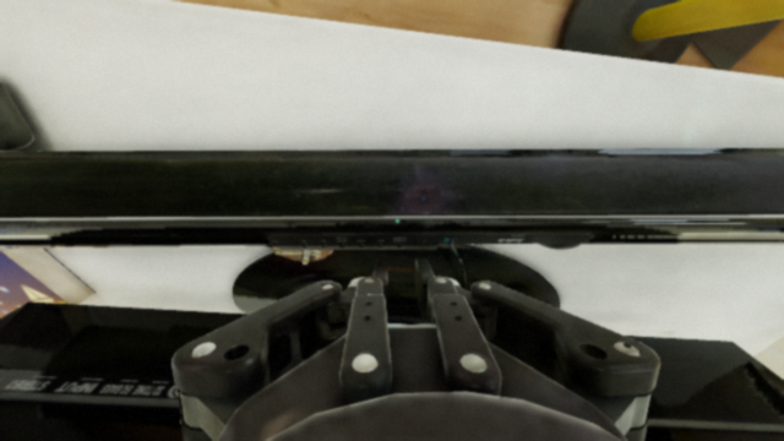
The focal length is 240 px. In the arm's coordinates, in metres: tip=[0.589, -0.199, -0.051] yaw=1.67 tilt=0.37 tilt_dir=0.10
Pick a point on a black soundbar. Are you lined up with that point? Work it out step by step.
Black soundbar: at (426, 183)
Spot straight below the gripper: (400, 249)
Offset right in the image ≈ 0.018 m
Offset up in the image ≈ 0.047 m
Image right, in the arm's axes = (cos(yaw), sin(yaw)) = (cos(1.67), sin(1.67)) = (-0.099, 0.995)
Image up, in the arm's axes = (-sin(yaw), cos(yaw)) = (-0.995, -0.099)
Move = offset right * image right + offset up * image up = 0.018 * (-0.099, 0.995) + 0.047 * (-0.995, -0.099) = (-0.049, 0.013) m
Goal = tip + move = (0.589, -0.199) + (-0.049, 0.013) = (0.540, -0.186) m
Length of the move = sqrt((-0.049)^2 + 0.013^2) = 0.051 m
Lined up (within 0.02 m)? 0.051 >= 0.02, so no
